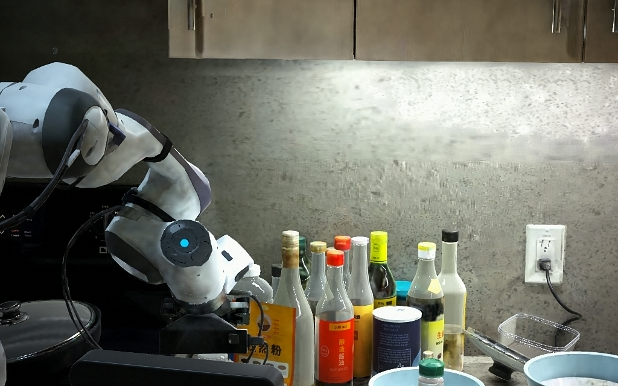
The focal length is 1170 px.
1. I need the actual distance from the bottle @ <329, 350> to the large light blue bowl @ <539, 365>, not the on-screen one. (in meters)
0.36m
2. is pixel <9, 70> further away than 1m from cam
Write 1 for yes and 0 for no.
1
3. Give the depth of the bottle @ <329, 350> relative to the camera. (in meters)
2.03m
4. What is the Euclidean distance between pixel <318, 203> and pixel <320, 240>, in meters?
0.07m
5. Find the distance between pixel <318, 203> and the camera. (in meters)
2.22m
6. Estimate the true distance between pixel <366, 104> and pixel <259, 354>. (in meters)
0.51m
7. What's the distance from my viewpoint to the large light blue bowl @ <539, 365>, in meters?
1.95m
